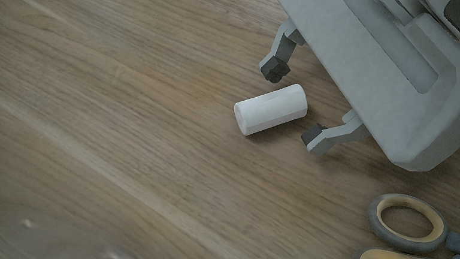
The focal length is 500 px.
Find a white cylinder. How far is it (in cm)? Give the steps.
Pixel: (270, 108)
Opposite edges: (237, 120), (306, 98)
Size in pixels = √((306 - 237)² + (120 - 98)²) = 72 px
Real size ≈ 5.7 cm
Depth = focal length · real size / size in pixels = 500 · 5.7 / 72 = 39.6 cm
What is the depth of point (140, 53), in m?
0.47
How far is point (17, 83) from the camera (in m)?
0.47
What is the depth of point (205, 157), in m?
0.40
